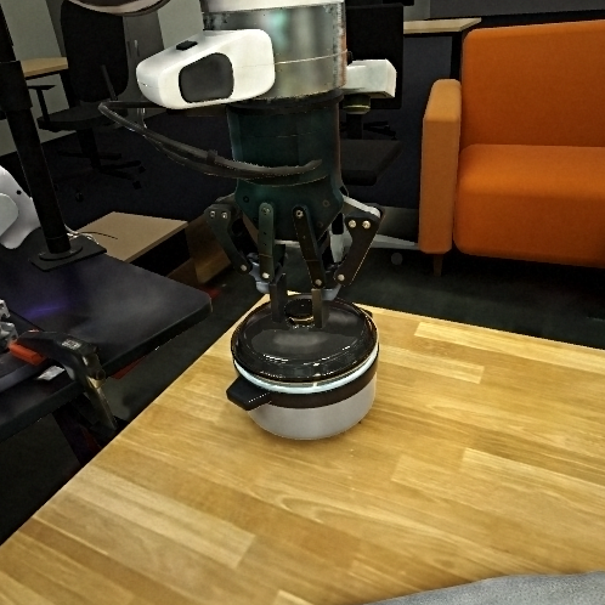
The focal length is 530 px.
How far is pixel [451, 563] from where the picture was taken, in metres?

0.34 meters

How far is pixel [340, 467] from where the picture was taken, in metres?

0.41 meters

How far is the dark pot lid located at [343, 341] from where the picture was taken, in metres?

0.42 meters

